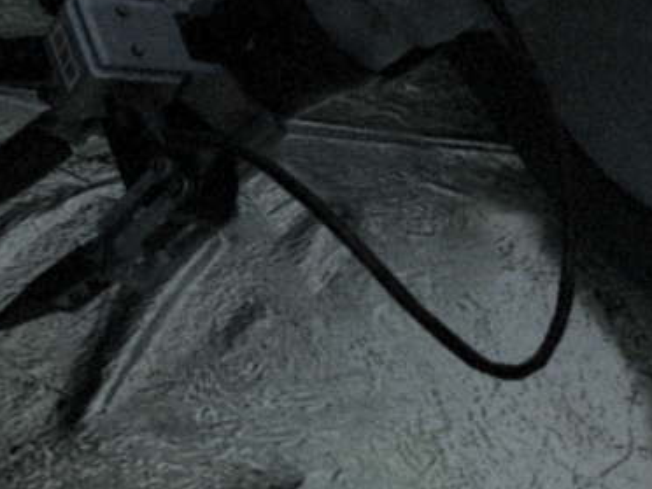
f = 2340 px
> Find the depth of pixel [354, 86].
a. 0.49 m
b. 0.14 m
c. 0.26 m
d. 0.91 m
d
> What's the camera depth reading for pixel [95, 321]?
a. 0.63 m
b. 1.24 m
b
> Which is the far one, pixel [83, 88] or pixel [160, 384]?
a. pixel [83, 88]
b. pixel [160, 384]
b
> Which sits closer to the camera, pixel [176, 435] or pixel [391, 184], in this frame?
a. pixel [176, 435]
b. pixel [391, 184]
a
> Pixel [365, 176] is how far from the camera?
a. 1.36 m
b. 1.94 m
c. 2.75 m
d. 3.89 m
a
